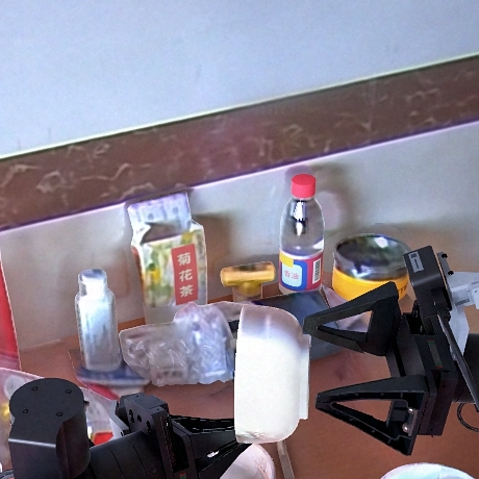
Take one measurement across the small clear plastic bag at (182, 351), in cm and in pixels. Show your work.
True span ≈ 9.0 cm
Opposite edges: (181, 309), (184, 383)
Span in pixels = √((184 - 181)² + (383 - 309)²) = 74 px
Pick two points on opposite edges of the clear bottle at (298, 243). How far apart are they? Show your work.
True span ≈ 5.4 cm
Opposite edges: (280, 243), (323, 245)
Span in pixels = √((323 - 280)² + (245 - 243)²) = 43 px
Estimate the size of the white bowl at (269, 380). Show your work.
True span ≈ 10.7 cm
Opposite edges: (269, 442), (275, 308)
Span in pixels = √((275 - 269)² + (442 - 308)²) = 134 px
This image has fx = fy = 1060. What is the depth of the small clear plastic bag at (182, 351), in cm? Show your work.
Depth = focal length × true span / span in pixels = 1060 × 9.0 / 74 = 128.9 cm
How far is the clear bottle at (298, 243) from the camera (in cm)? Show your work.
Depth = focal length × true span / span in pixels = 1060 × 5.4 / 43 = 133.1 cm
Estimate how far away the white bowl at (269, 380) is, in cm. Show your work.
Depth = focal length × true span / span in pixels = 1060 × 10.7 / 134 = 84.6 cm
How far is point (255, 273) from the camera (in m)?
1.352
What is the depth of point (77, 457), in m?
0.793
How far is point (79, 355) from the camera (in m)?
1.319
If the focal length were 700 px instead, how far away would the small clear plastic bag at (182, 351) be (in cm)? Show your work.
Depth = focal length × true span / span in pixels = 700 × 9.0 / 74 = 85.1 cm
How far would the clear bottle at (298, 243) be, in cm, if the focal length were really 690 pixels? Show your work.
Depth = focal length × true span / span in pixels = 690 × 5.4 / 43 = 86.7 cm
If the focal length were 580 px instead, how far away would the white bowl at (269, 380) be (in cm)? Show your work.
Depth = focal length × true span / span in pixels = 580 × 10.7 / 134 = 46.3 cm
